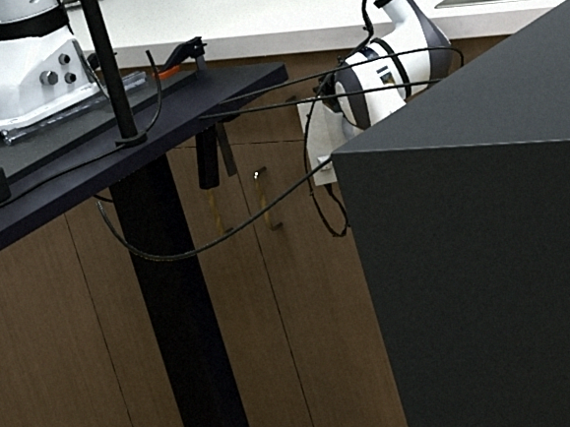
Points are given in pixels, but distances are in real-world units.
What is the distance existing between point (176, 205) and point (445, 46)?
59.8cm

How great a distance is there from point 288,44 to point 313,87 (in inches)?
3.57

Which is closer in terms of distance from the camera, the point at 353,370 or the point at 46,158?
the point at 46,158

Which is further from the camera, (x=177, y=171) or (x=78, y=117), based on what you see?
(x=177, y=171)

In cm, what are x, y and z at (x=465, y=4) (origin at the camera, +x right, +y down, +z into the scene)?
(27.5, -31.9, 417.0)

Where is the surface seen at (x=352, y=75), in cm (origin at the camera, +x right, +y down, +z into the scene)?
(10.0, -20.3, 401.8)

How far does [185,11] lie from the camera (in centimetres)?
470.9

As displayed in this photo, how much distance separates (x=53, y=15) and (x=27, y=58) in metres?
0.082

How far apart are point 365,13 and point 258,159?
52.3cm

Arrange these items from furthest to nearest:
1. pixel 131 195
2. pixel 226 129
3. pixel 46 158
pixel 226 129 → pixel 131 195 → pixel 46 158

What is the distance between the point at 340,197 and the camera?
446.9cm

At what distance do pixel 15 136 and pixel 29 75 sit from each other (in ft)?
0.308

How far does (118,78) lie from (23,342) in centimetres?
130.9

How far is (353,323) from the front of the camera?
179.63 inches

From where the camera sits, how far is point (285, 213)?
4.558m

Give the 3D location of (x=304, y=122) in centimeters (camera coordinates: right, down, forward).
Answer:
(3.0, -13.8, 414.9)

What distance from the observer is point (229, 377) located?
437.5 cm

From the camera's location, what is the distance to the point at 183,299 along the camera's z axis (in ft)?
14.107

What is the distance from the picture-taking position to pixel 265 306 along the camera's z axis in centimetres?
467.2

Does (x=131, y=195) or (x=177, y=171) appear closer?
(x=131, y=195)

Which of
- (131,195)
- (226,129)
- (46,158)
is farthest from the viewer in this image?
(226,129)

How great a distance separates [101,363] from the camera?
498.2cm

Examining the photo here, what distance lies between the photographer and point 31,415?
516.2 cm
